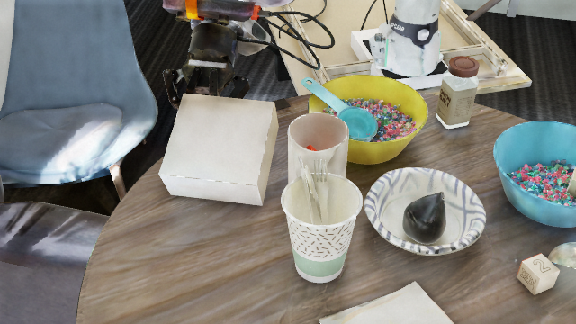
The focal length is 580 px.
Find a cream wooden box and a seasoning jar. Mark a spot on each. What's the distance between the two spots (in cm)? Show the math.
Cream wooden box: at (202, 138), depth ≈ 77.4 cm
Seasoning jar: at (454, 108), depth ≈ 88.5 cm
Difference across the image ≈ 37.3 cm
Depth difference = 88.5 - 77.4 = 11.1 cm
Total distance = sqrt(difference across the image^2 + depth difference^2) = sqrt(37.3^2 + 11.1^2) = 38.9 cm
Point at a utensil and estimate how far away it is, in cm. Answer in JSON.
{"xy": [357, 129], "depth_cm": 87.2}
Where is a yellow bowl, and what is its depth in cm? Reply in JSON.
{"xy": [365, 85], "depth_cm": 91.6}
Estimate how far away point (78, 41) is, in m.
2.149
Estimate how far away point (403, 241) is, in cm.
68.2
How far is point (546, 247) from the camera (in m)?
0.727
